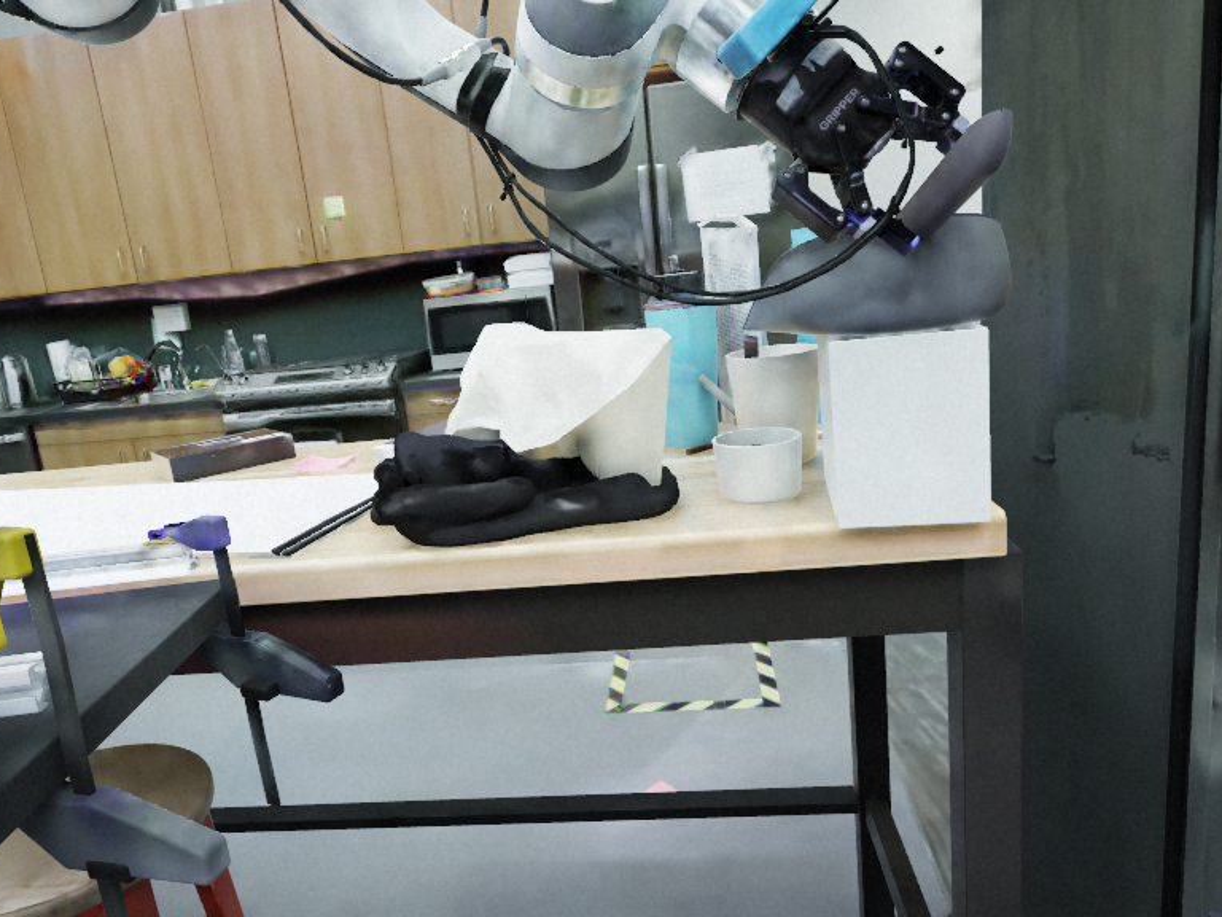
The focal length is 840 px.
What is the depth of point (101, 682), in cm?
53.3
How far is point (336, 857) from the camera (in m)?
1.913
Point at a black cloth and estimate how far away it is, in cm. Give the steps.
Pixel: (489, 503)
Edges: (378, 485), (671, 509)
Apparent span = √((671 - 378)² + (509 - 485)²) = 294 px
Actual span ≈ 26.6 cm
Distance from the camera = focal length · actual span / apparent span = 840 · 26.6 / 294 = 76.0 cm
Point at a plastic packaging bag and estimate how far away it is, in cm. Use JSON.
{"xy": [732, 247], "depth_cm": 109.7}
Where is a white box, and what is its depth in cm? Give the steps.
Pixel: (888, 398)
Edges: (901, 332), (910, 525)
Apparent span = √((910 - 901)² + (525 - 332)²) = 193 px
Actual span ≈ 15.4 cm
Distance from the camera = focal length · actual span / apparent span = 840 · 15.4 / 193 = 67.0 cm
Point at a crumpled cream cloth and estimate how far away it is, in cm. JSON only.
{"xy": [568, 416], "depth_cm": 78.5}
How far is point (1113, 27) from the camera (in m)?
0.985
